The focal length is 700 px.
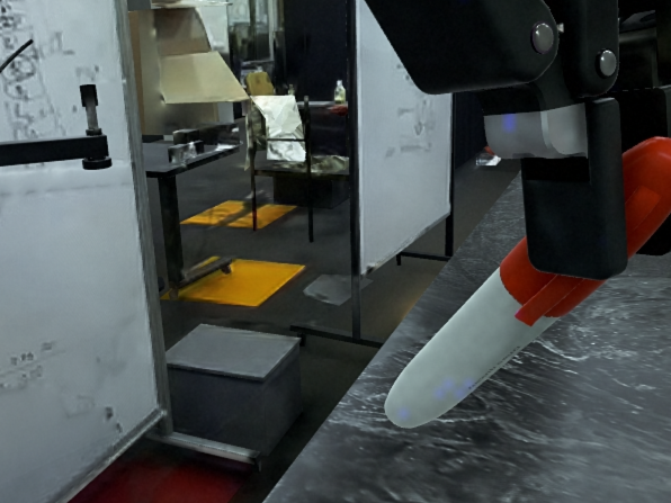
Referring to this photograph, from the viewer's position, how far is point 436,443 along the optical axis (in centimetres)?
49.2

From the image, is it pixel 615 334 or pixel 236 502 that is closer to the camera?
pixel 615 334

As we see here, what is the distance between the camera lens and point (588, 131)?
5.68 inches

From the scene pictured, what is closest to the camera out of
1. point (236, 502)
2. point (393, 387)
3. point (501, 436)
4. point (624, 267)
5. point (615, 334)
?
point (624, 267)

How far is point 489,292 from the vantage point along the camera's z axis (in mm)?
189

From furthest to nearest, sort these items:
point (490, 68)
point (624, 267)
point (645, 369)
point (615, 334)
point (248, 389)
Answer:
1. point (248, 389)
2. point (615, 334)
3. point (645, 369)
4. point (624, 267)
5. point (490, 68)

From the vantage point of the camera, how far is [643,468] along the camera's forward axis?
46.2cm

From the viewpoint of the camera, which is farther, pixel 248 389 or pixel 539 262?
pixel 248 389

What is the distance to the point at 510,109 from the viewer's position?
0.468 ft

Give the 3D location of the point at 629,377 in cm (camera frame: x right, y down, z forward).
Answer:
(23.4, 10.1, 57.5)

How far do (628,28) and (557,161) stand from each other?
3.7 cm

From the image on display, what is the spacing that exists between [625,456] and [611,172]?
38.7 centimetres

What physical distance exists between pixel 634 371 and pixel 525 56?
1.711 feet

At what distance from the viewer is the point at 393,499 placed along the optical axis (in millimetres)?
437

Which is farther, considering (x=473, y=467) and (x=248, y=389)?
(x=248, y=389)

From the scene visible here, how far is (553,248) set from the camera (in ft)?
0.520

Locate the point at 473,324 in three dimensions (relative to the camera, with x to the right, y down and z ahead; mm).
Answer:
(38, 20, 196)

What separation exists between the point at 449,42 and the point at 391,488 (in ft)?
1.213

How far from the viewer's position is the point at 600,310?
0.704 m

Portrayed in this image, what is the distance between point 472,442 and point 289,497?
13.6 cm

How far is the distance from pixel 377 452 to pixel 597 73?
0.388 m

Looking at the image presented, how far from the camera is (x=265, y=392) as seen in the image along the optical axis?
208.0cm

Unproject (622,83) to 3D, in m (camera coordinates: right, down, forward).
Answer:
(0.065, -0.038, 0.163)
